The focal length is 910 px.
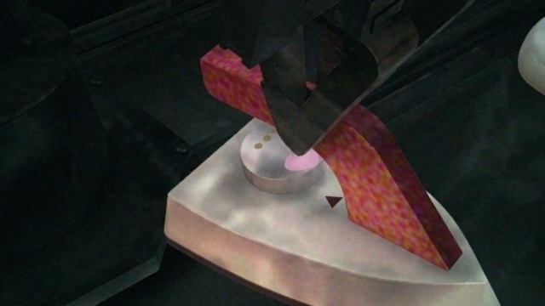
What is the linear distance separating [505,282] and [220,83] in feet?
0.632

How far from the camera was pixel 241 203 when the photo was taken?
33.4 cm

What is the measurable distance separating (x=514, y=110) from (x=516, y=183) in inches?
2.77

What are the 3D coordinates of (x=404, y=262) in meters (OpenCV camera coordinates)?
(0.045, 0.037, 0.306)

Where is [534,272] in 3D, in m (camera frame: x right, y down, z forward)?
(0.126, 0.058, 0.438)

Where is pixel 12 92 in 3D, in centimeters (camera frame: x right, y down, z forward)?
(-11.2, -2.6, 38.9)

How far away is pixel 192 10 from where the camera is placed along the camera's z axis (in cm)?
65.5

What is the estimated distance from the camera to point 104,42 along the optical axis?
610 millimetres

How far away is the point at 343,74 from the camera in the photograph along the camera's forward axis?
0.237 meters

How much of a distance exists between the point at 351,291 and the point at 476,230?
172 millimetres

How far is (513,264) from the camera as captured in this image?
443mm

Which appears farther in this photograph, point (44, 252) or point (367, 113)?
point (44, 252)

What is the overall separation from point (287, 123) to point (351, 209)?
47 millimetres

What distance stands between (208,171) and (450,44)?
288mm

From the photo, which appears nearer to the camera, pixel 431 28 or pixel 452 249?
pixel 431 28

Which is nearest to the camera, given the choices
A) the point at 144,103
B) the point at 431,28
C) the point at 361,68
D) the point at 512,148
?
the point at 361,68

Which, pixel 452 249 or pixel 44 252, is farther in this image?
pixel 44 252

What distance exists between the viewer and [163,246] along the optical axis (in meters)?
0.423

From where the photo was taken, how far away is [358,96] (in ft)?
0.779

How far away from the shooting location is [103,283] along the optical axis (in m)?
0.398

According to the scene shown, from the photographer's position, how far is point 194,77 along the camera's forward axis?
0.595 metres

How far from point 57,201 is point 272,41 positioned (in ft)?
0.800

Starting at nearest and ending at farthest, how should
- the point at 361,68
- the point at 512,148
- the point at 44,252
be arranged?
the point at 361,68
the point at 44,252
the point at 512,148
